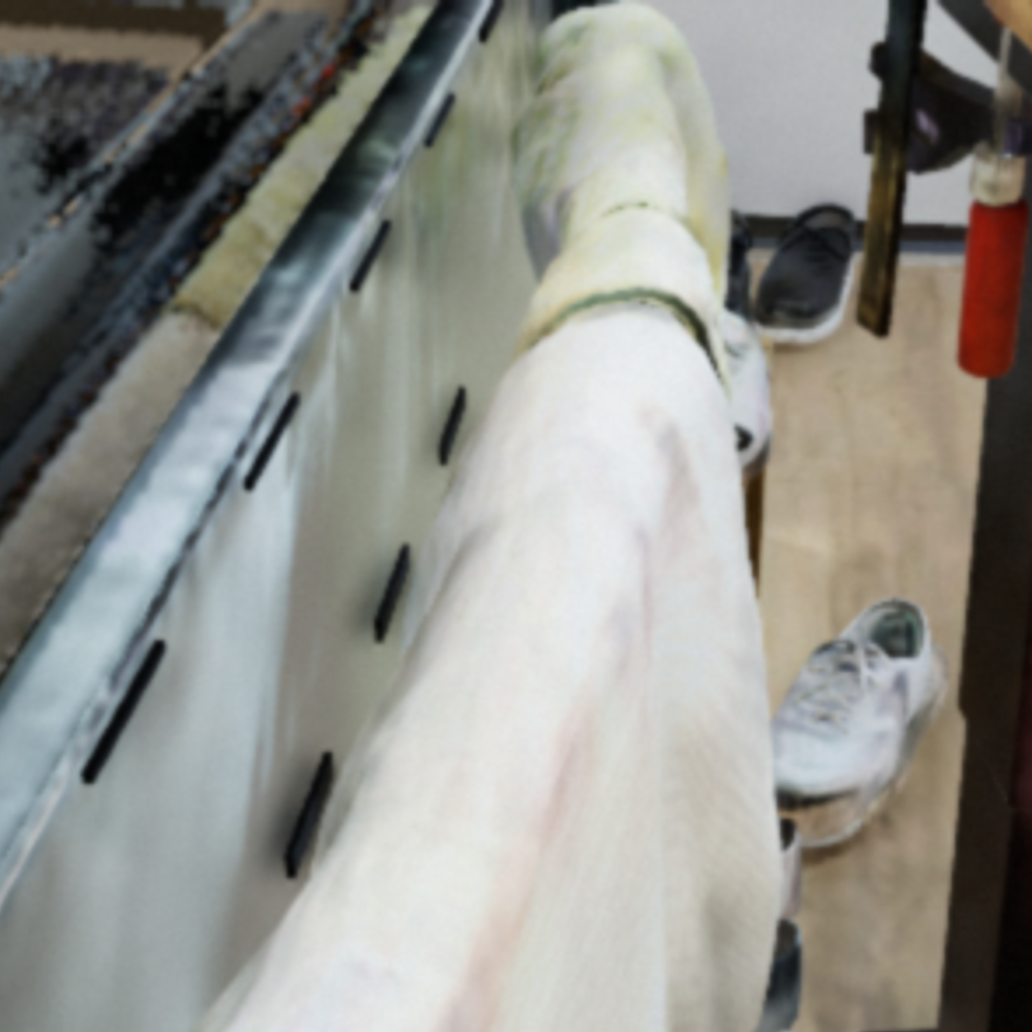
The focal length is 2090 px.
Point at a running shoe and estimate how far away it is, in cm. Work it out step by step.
Position in the image: (879, 662)
Endpoints: (787, 689), (916, 753)
Apparent size = sqrt((916 - 787)**2 + (753 - 689)**2) = 144 px
Real size ~ 11.4 cm
Distance from the camera = focal length * real size / apparent size = 2090 * 11.4 / 144 = 165.5 cm
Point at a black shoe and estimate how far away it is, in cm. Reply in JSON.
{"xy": [788, 292], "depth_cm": 237.5}
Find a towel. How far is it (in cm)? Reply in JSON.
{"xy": [610, 229], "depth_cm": 48.7}
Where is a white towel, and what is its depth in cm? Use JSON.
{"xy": [404, 1030], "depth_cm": 27.4}
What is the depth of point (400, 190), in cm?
47.5
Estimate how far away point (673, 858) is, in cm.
42.4
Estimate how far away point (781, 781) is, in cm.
162.4
